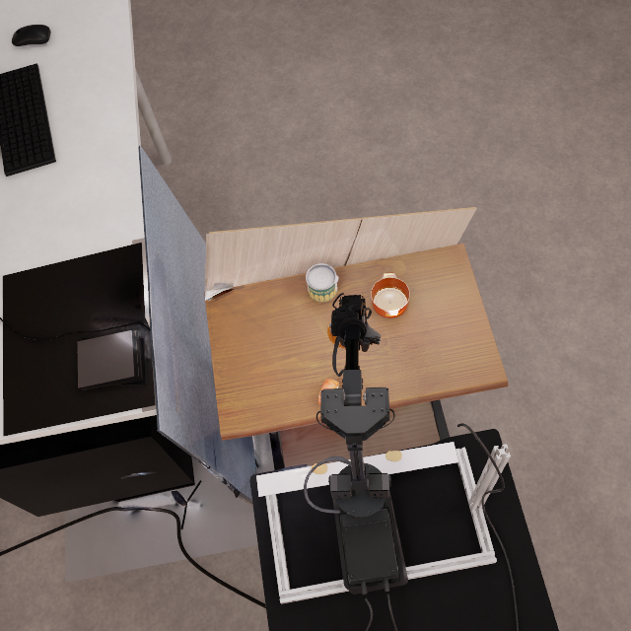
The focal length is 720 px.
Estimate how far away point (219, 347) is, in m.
1.557
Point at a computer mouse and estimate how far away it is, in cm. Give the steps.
Pixel: (22, 35)
Edges: (12, 36), (51, 33)
Apparent size = √((51 − 12)² + (36 − 33)²) = 39 px
Real size ≈ 10.7 cm
Distance = focal length × real size / apparent size = 720 × 10.7 / 39 = 197.5 cm
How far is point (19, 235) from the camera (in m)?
1.726
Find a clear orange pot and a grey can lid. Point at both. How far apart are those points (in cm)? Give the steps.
Clear orange pot: pixel (388, 306), depth ≈ 156.6 cm
Grey can lid: pixel (316, 278), depth ≈ 155.8 cm
Gap across the image ≈ 16.7 cm
Depth gap = 156.6 − 155.8 = 0.8 cm
Distance = √(gap across the image² + depth gap²) = √(16.7² + 0.8²) = 16.7 cm
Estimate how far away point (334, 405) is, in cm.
106.1
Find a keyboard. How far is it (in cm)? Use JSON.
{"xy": [20, 136], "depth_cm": 185.1}
